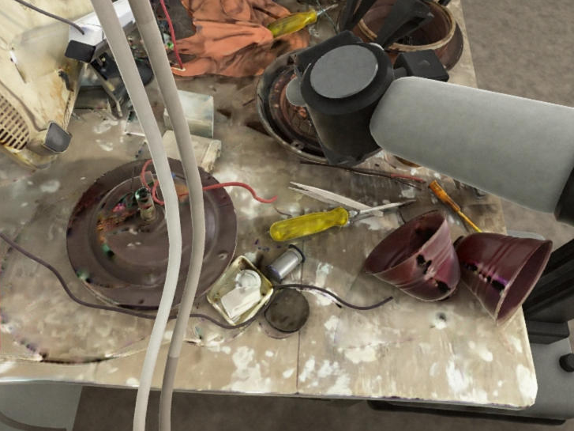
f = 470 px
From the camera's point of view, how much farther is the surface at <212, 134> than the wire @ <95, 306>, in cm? 16.0 centimetres
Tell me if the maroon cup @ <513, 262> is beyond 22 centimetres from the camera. yes
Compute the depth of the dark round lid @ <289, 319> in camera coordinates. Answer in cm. 54.2 centimetres
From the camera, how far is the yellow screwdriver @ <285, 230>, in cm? 57.4 centimetres
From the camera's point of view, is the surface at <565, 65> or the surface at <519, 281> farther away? the surface at <565, 65>
